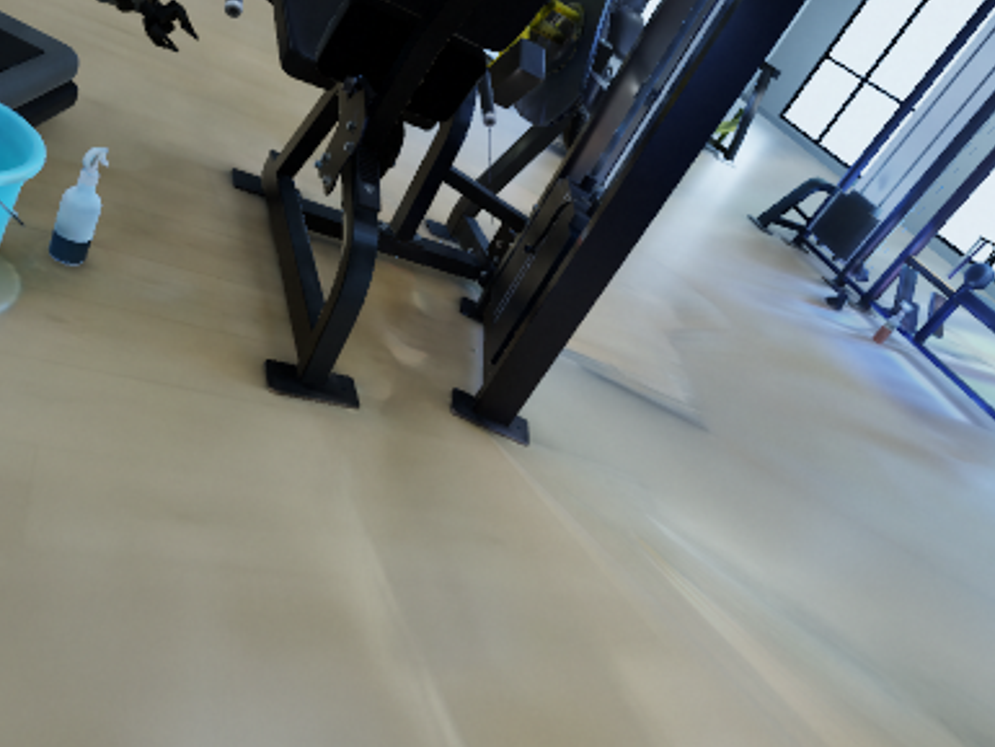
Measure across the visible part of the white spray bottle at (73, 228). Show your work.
Physical span ≈ 16.4 cm
Edge pixels: (63, 263), (86, 186)
Span in the image = √((86 - 63)² + (263 - 186)²) = 80 px
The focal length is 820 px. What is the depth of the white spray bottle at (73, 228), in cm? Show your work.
Distance = focal length × physical span / span in the image = 820 × 16.4 / 80 = 168.1 cm
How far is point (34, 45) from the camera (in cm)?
181.9
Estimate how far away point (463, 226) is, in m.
2.59
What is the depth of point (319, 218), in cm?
215.6
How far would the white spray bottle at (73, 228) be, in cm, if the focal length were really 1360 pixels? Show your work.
Distance = focal length × physical span / span in the image = 1360 × 16.4 / 80 = 278.8 cm
